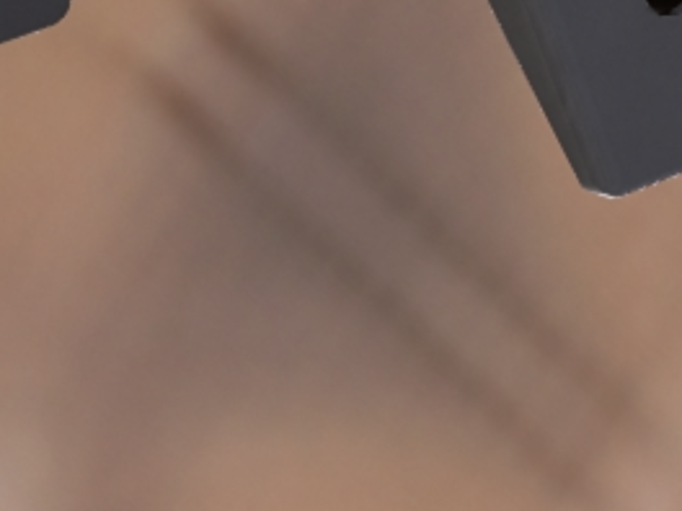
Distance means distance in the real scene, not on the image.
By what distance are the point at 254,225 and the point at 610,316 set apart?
8.0 cm

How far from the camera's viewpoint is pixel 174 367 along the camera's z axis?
1.385 metres

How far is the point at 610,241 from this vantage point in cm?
133.1

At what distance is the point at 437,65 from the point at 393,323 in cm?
4.9

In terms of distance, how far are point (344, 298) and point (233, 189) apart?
0.032 metres

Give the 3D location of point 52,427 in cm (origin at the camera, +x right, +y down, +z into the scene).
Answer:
(-5.6, 3.3, 140.1)

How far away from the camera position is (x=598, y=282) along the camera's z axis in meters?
1.333

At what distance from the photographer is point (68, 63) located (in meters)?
1.397

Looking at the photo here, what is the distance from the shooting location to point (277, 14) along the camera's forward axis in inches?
53.94

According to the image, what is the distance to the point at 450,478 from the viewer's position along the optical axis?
53.21 inches

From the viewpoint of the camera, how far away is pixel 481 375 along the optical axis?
4.420ft

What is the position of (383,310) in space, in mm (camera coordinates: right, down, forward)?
(8, 10, 1359)

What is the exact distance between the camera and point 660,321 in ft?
4.349

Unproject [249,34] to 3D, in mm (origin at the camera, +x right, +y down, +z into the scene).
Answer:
(-17, -42, 1374)

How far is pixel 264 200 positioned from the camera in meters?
1.373
